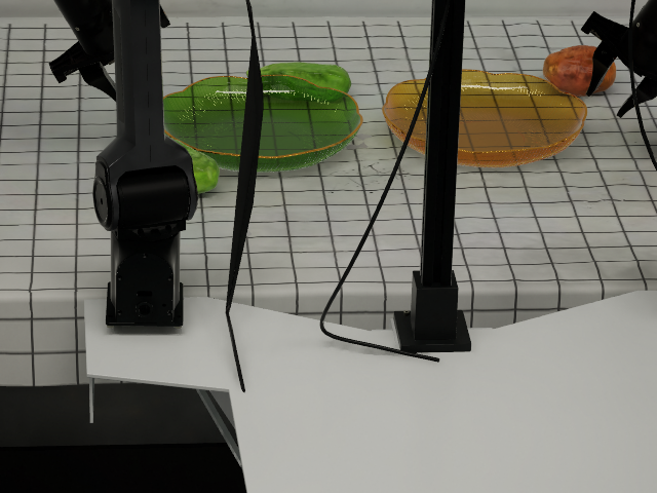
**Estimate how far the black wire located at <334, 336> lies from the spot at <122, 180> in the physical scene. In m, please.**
0.27 meters.

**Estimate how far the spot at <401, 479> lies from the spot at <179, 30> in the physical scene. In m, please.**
1.14 meters.

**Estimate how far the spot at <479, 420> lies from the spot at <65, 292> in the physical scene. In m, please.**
0.50 meters.

